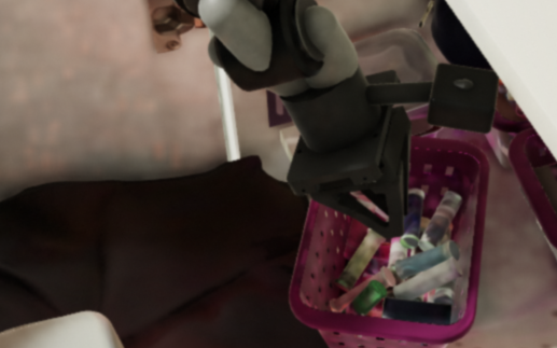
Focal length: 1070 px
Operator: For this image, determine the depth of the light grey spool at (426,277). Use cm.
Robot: around 81 centimeters
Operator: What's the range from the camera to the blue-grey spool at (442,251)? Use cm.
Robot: around 82 centimeters
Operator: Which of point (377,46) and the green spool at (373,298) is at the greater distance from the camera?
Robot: point (377,46)
